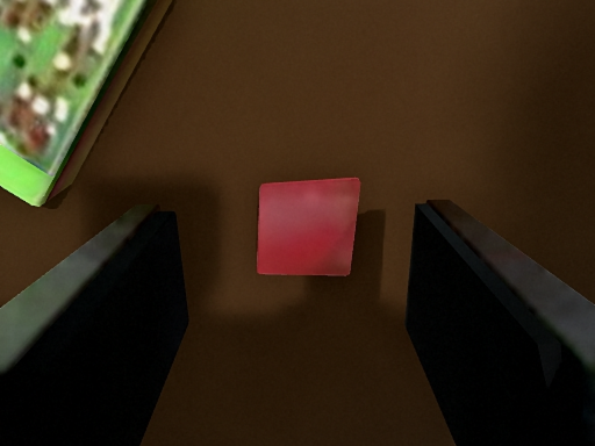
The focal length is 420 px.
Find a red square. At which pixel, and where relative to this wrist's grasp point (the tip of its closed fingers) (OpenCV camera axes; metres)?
(313,214), offset (0.004, -0.010, 0.018)

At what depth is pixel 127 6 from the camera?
0.079 m

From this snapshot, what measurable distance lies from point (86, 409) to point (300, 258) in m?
0.063

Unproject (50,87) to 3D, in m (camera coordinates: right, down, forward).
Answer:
(-0.049, -0.027, 0.084)

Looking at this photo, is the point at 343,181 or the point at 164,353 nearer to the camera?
the point at 164,353

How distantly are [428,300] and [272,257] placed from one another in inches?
1.68

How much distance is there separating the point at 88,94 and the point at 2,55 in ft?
0.056

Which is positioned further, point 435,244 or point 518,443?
point 435,244

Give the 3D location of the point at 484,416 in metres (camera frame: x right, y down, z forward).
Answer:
(0.020, 0.021, 0.046)

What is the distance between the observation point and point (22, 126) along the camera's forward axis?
0.087m

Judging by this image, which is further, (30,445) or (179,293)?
(179,293)

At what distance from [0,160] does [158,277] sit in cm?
5.2

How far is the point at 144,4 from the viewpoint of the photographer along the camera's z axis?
7.9cm

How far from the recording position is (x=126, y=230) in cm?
6.1

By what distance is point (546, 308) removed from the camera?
4.1 centimetres

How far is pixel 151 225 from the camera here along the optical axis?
6.5 centimetres

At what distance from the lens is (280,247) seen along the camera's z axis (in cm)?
9.8

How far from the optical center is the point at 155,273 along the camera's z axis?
2.40 inches
